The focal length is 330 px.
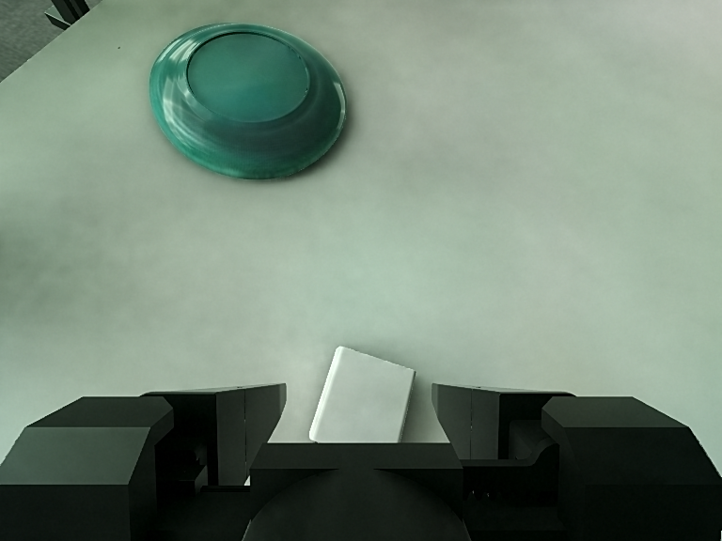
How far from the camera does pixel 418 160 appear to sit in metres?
0.32

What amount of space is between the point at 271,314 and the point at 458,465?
0.659 feet

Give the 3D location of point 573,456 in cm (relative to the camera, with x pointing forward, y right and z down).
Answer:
(8.3, 5.3, 4.7)

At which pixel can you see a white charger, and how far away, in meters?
[362,379], 0.225 meters

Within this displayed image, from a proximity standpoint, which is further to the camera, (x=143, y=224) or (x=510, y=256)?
(x=510, y=256)

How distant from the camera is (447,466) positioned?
0.245 ft

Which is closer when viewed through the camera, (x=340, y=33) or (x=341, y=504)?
(x=341, y=504)

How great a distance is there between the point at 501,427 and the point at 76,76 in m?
0.41

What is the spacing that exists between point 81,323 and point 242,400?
18.2cm

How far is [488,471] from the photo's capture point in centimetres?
9.2

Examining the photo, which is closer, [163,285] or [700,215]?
[163,285]

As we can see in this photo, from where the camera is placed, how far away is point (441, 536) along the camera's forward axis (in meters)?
0.06

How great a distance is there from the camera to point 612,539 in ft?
0.26

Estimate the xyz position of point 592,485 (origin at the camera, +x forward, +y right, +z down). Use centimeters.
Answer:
(7.9, 5.5, 5.1)

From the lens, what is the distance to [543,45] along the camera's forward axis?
41.3 cm

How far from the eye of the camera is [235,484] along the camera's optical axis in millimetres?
122

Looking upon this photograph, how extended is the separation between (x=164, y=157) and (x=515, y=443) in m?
0.32

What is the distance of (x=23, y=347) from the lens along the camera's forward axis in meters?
0.22

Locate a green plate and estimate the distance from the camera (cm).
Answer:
(219, 82), 28.1 cm
